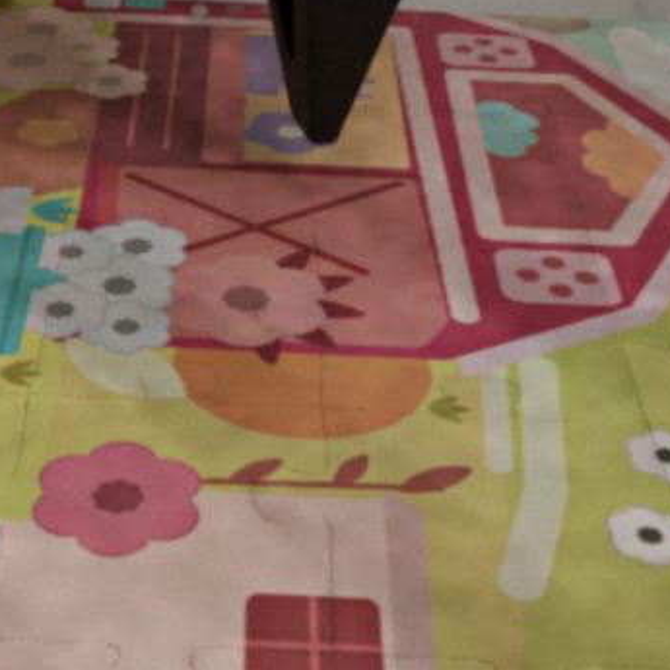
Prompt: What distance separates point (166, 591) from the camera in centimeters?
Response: 20.6cm.

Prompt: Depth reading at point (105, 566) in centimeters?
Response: 20.9cm.

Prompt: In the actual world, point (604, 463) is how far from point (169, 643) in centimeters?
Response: 7.3cm.

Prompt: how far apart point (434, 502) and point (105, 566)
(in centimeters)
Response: 4.7cm.

